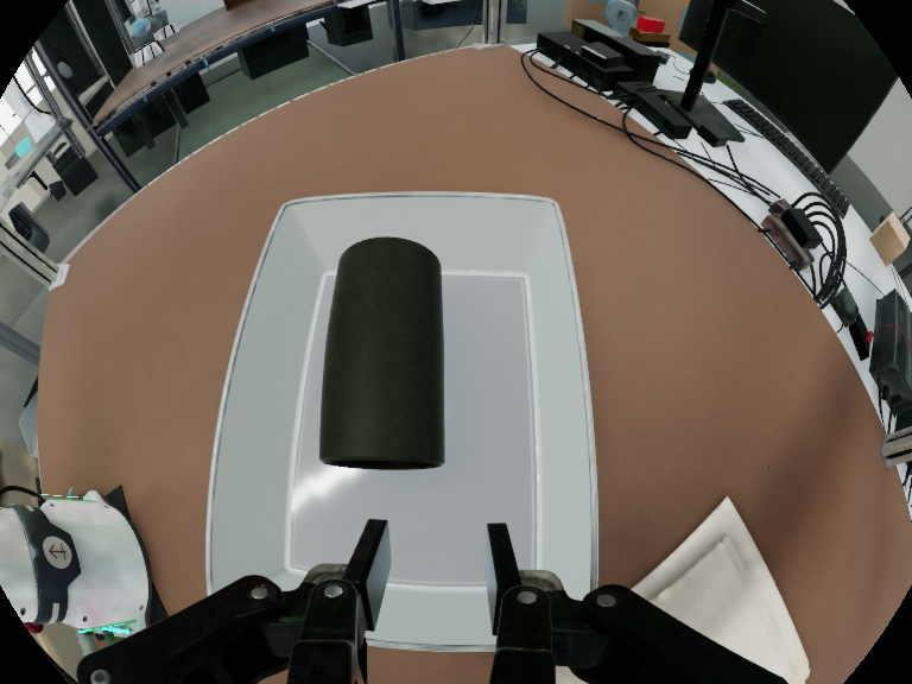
Centering the claw on the dark vase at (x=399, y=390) means moving it 2.9 cm left and 3.9 cm up.
Centering the claw on the surface at (x=233, y=369) means moving it 14.8 cm left and 5.0 cm up.
The Euclidean distance from the gripper fingertips to the surface at (x=715, y=439) is 32.1 cm.
Centering the tool tip on the surface at (x=689, y=511) calls for a sideways translation of 22.7 cm right.
Depth-wise, along the approach, the dark vase lies in front of the fingers by 10.6 cm.
The along-axis distance from the fingertips to the surface at (x=233, y=369) works out to 9.9 cm.
